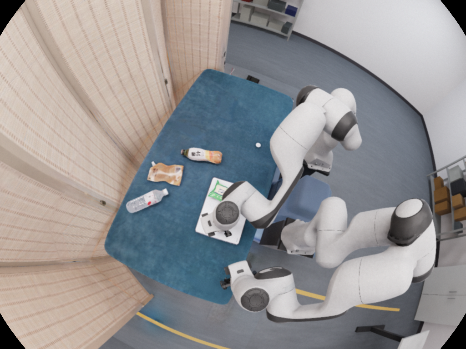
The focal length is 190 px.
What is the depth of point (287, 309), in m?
0.406
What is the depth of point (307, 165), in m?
1.032
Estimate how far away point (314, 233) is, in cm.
65.1
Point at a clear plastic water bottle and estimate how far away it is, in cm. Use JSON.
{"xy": [145, 199], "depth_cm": 81.7}
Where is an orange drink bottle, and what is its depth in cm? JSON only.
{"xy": [191, 152], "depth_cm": 92.5}
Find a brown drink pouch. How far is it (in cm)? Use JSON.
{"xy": [169, 173], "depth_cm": 91.6}
